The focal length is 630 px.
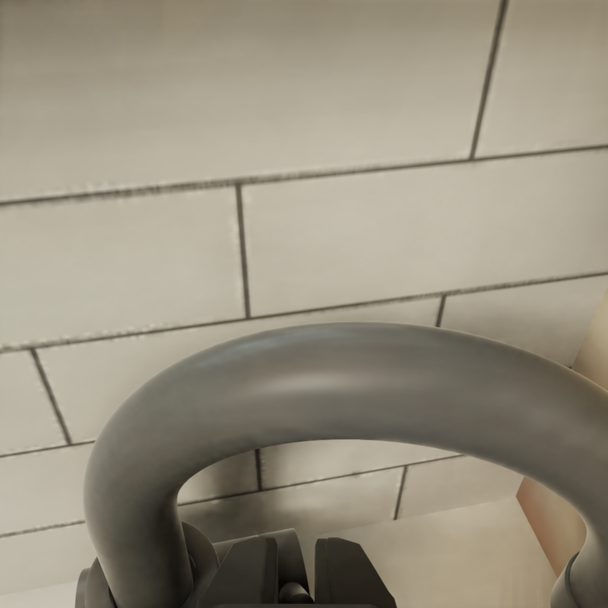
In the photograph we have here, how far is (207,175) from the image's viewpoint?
12.2 centimetres

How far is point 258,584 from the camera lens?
0.459 feet

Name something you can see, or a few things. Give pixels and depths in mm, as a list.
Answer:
- tap spout (539,437): 95 mm

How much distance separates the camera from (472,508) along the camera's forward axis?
23.3cm

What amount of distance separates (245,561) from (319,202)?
3.39 inches

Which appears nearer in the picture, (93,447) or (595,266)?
(93,447)

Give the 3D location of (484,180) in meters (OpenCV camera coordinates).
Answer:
(0.039, -0.027, 0.136)

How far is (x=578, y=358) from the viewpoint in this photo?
18.5cm

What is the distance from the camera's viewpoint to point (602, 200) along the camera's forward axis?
14.7cm

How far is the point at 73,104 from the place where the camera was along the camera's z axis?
0.356 ft

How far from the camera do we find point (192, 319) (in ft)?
0.479

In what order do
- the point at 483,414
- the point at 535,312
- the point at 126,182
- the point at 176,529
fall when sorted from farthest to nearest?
the point at 535,312
the point at 176,529
the point at 126,182
the point at 483,414

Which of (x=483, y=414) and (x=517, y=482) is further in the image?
(x=517, y=482)

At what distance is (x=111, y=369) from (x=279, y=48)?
0.084 meters

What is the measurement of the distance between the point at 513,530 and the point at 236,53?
19.2 centimetres

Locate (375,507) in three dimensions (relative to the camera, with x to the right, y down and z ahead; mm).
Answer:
(25, 71, 221)

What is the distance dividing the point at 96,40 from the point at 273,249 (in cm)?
5.4

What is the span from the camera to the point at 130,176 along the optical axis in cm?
11.9
